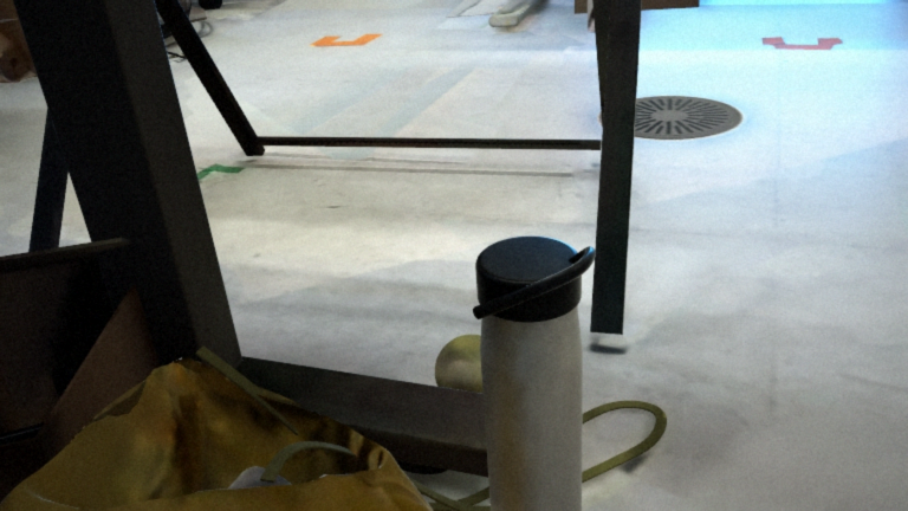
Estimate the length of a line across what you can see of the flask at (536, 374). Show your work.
Actual span ≈ 5.7 cm
Endpoints: (481, 371), (582, 377)
Span in the image = sqrt((582 - 481)^2 + (377 - 371)^2) = 101 px
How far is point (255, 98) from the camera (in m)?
1.661
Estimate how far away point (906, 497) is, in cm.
59.0
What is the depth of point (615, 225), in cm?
78.7
